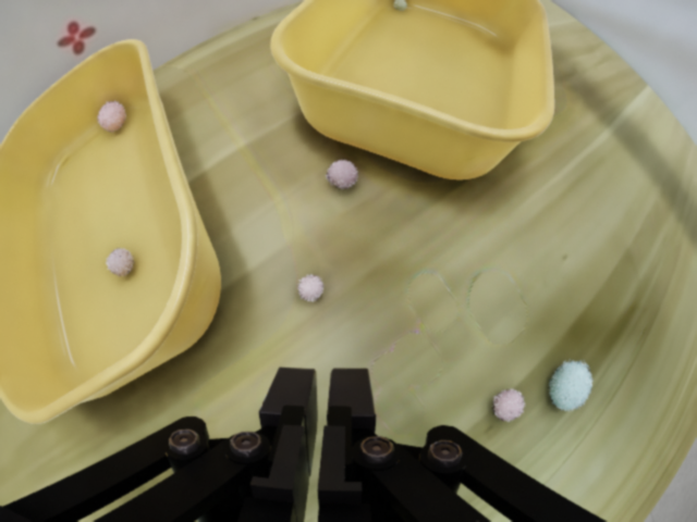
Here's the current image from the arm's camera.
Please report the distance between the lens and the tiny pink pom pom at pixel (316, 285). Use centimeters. about 16.0cm
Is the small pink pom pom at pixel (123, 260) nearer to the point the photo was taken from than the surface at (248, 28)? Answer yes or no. yes
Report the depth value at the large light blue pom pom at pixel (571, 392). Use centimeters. about 13.1cm
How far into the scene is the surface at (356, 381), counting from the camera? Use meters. about 0.060m
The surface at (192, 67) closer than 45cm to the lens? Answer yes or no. yes
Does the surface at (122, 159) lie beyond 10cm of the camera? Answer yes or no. yes
